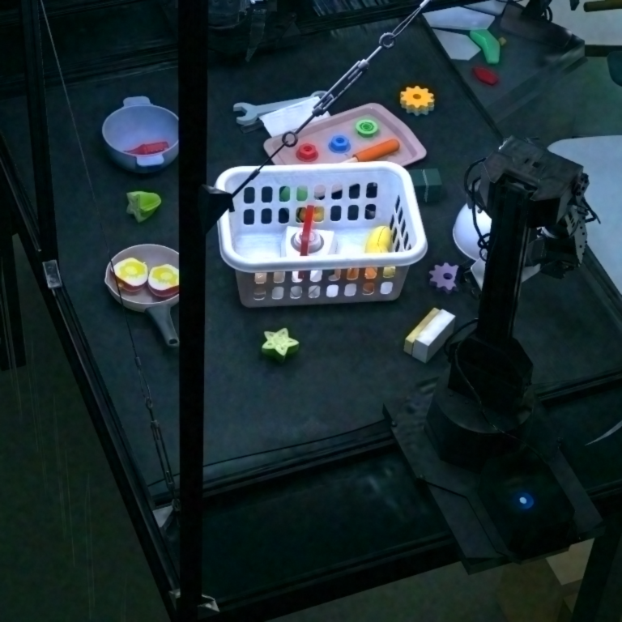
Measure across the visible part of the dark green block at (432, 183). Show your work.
Physical size ≈ 5.0 cm
Edges: (431, 168), (434, 202)
Size in the image = √((434 - 431)² + (202 - 168)²) = 34 px
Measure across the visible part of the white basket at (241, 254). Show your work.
Physical size ≈ 27.9 cm
Edges: (218, 238), (423, 228)
Size in the image = √((423 - 218)² + (238 - 228)²) = 205 px
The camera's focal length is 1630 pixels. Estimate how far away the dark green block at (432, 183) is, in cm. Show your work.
Depth = focal length · physical size / size in the image = 1630 · 5.0 / 34 = 239.7 cm
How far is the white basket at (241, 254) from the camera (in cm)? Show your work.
Depth = focal length · physical size / size in the image = 1630 · 27.9 / 205 = 221.8 cm
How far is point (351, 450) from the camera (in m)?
2.075
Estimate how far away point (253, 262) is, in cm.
215.7
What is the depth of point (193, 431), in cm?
166.7
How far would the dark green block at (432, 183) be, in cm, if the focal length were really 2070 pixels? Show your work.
Depth = focal length · physical size / size in the image = 2070 · 5.0 / 34 = 304.4 cm
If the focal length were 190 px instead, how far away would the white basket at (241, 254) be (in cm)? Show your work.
Depth = focal length · physical size / size in the image = 190 · 27.9 / 205 = 25.9 cm
